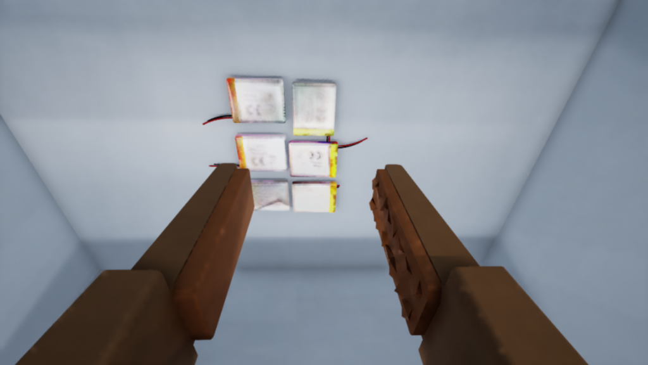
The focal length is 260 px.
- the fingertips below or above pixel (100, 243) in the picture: above
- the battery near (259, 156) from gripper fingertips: 0.087 metres
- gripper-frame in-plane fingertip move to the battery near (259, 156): 0.030 metres left / 0.028 metres down
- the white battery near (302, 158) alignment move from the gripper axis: 0.006 metres left / 0.029 metres down
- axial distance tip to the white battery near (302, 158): 0.077 metres
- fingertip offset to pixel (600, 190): 0.135 metres right / 0.031 metres down / 0.042 metres forward
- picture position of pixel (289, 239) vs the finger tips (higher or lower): lower
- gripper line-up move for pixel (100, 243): 0.150 metres left / 0.095 metres down
